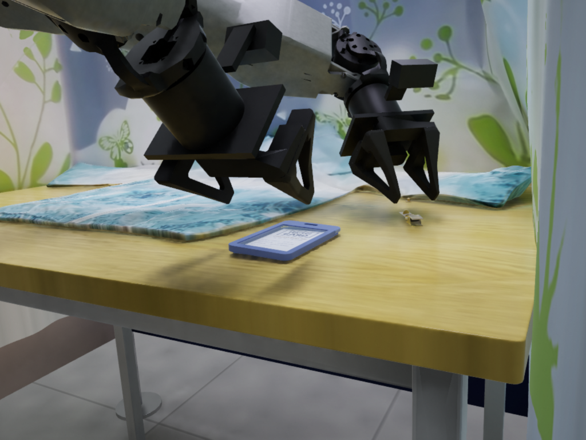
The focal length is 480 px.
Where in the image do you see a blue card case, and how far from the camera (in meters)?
(285, 238), 0.454 meters

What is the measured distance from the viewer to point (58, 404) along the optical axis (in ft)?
5.048

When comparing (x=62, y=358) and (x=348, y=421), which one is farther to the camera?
(x=348, y=421)

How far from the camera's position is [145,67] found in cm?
30.4

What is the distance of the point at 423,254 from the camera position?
40.8 centimetres

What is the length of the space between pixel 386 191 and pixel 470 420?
1.099 meters

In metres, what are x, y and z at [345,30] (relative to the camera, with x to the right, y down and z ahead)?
(0.069, -0.249, 0.626)

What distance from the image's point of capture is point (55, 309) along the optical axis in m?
0.492

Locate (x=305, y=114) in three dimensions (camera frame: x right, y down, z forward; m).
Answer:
(0.010, -0.081, 0.364)

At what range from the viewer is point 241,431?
4.465 ft

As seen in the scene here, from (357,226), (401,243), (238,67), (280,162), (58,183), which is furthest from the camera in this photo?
(58,183)

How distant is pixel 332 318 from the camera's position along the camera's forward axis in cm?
29.5

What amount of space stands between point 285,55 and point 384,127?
15.2cm

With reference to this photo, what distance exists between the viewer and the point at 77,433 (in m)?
1.385

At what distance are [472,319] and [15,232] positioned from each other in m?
0.542

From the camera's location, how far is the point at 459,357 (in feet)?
0.862

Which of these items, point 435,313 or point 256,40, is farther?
point 256,40

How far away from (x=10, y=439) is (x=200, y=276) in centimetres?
137.5
